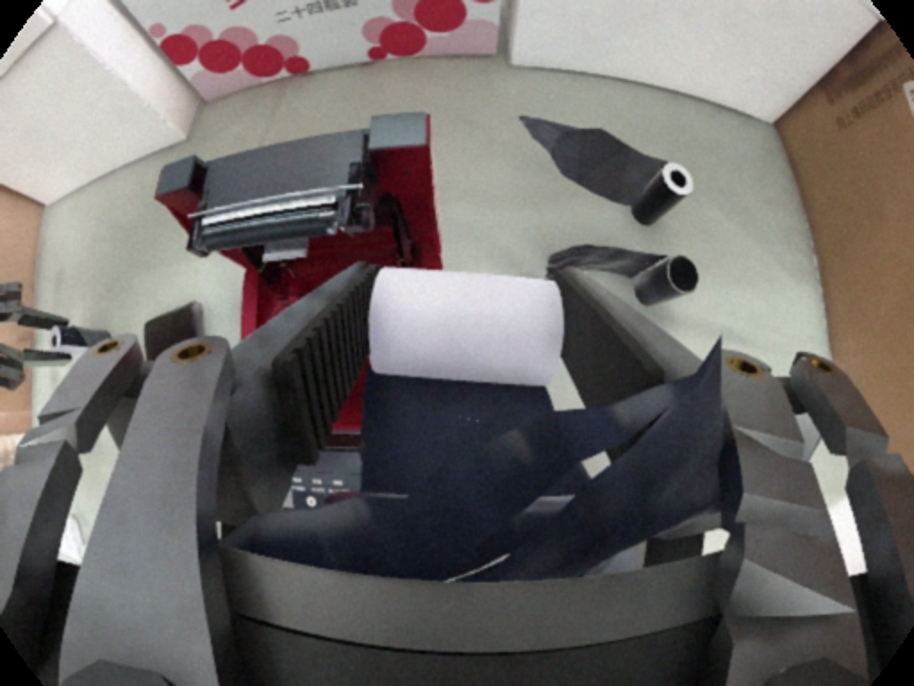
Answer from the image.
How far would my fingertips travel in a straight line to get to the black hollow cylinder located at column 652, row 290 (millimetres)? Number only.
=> 191
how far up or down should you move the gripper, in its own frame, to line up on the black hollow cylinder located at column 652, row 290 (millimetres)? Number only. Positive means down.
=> 32
